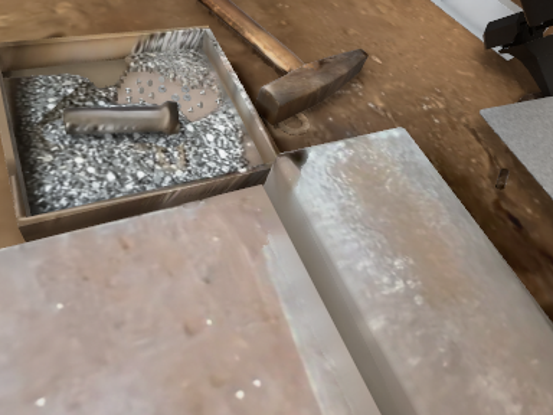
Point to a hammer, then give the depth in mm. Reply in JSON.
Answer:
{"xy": [314, 88], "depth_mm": 358}

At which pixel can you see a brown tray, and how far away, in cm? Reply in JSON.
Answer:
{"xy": [41, 55], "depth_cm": 31.2}

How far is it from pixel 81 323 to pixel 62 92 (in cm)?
18.9

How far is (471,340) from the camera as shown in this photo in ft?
0.789

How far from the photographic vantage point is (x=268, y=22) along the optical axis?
17.39 inches

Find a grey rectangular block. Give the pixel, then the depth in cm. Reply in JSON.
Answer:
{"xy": [414, 290], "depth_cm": 24.8}

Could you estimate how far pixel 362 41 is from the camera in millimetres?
468

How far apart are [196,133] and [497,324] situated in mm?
241

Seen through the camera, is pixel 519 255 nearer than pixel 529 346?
No

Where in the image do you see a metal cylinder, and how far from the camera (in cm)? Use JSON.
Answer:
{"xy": [138, 117], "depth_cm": 29.0}

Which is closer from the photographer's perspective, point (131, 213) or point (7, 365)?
point (7, 365)

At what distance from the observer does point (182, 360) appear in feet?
0.726

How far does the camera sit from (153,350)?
220 millimetres

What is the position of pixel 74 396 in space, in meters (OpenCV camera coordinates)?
(-0.102, 0.095, 0.198)

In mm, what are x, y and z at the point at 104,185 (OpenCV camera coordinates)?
(-120, -16, 276)

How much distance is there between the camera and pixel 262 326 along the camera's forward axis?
245mm

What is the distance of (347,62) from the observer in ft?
1.295

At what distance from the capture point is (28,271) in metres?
0.222

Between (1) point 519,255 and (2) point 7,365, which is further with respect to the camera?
(1) point 519,255

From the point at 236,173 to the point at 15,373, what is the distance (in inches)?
6.92

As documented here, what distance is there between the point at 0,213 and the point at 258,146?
18.9cm
